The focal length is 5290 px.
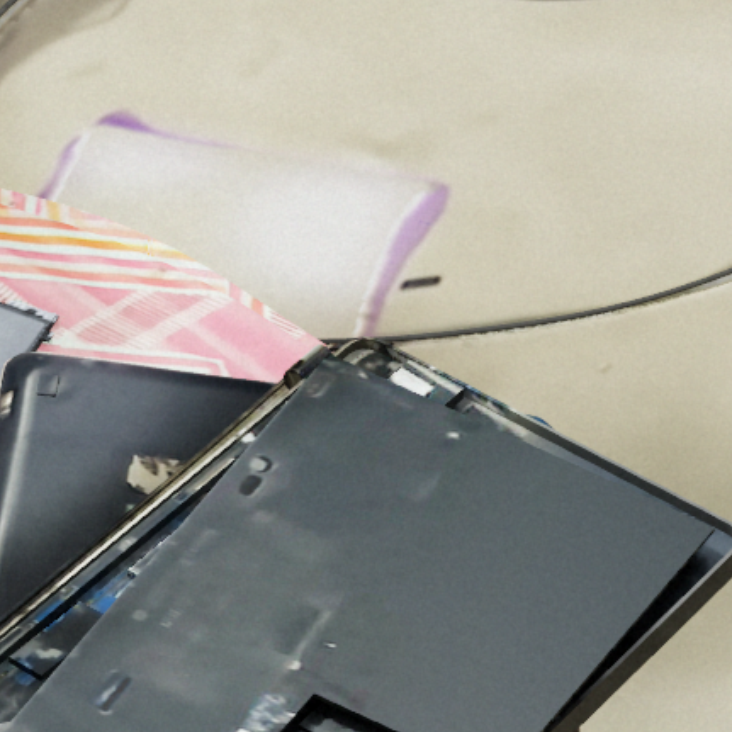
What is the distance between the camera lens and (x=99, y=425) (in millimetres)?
2461

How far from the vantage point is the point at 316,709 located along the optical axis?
2309 millimetres

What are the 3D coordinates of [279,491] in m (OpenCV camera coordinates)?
(-0.039, 0.057, 2.395)

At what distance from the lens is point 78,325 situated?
2.561 m

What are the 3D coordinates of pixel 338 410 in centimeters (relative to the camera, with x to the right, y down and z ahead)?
(-1.3, 2.0, 244.1)

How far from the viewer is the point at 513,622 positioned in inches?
92.34

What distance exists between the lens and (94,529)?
94.87 inches

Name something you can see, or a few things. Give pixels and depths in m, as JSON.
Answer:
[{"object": "dark grey disassembled laptop", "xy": [286, 709], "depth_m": 2.291}]

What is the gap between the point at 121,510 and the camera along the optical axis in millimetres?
2420

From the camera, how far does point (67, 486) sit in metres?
2.430

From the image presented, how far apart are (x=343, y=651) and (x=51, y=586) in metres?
0.143

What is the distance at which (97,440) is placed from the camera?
2453 millimetres
